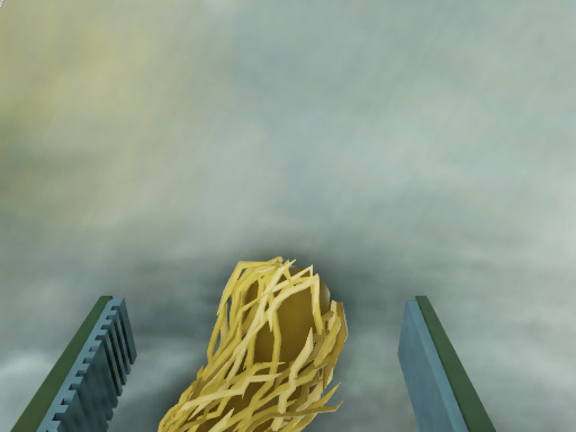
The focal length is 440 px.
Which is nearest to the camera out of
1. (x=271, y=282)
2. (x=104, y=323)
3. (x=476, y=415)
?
(x=476, y=415)

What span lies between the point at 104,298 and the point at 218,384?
0.047m

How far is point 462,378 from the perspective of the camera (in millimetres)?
106

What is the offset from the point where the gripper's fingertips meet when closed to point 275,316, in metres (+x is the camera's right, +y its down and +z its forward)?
(0.003, -0.002, 0.006)

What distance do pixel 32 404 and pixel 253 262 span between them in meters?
0.072

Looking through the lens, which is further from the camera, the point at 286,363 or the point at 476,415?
the point at 286,363

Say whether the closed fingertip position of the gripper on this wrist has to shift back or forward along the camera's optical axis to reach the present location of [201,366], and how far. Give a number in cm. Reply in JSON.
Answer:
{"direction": "forward", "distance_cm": 1.9}

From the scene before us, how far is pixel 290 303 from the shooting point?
0.145 m

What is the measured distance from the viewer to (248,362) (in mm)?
145

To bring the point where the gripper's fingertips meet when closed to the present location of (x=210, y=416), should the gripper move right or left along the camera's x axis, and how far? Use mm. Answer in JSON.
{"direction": "left", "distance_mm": 18}

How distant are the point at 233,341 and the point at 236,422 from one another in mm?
28

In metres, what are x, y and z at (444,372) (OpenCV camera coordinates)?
(0.038, 0.038, 0.108)

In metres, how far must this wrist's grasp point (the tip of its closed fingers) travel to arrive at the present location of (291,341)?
0.013

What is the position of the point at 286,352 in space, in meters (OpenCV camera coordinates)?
(-0.001, 0.045, 0.146)

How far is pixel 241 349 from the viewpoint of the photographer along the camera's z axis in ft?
0.482

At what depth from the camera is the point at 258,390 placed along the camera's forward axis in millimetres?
145

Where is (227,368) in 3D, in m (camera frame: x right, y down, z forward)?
(-0.020, 0.051, 0.148)

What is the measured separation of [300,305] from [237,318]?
2.1 cm

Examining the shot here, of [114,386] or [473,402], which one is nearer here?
[473,402]

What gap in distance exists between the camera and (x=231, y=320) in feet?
0.492

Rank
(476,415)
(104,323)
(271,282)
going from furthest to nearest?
(271,282)
(104,323)
(476,415)

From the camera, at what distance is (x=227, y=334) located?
15.3cm

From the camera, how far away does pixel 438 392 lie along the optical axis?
0.104 m

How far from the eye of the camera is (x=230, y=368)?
5.88 inches

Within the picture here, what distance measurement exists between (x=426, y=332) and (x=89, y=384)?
8.8 centimetres

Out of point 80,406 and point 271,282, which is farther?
point 271,282

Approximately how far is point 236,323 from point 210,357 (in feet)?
0.061
